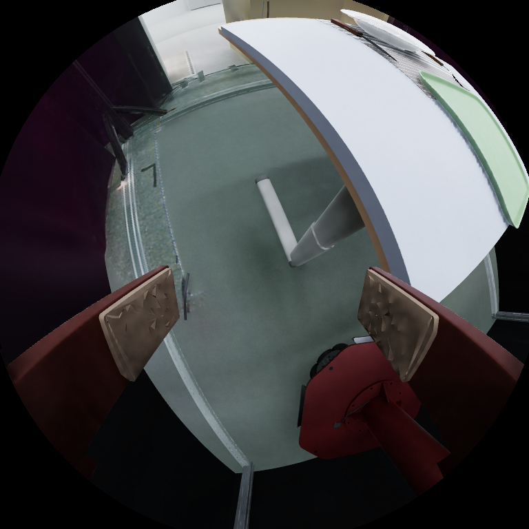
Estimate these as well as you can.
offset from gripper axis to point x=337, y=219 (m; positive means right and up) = +0.10, +0.02
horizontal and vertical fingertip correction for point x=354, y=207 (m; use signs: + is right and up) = +0.10, +0.04
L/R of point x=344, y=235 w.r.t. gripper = right
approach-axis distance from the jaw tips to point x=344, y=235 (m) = 0.19
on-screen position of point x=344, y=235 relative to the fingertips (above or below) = above
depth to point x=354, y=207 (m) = 0.19
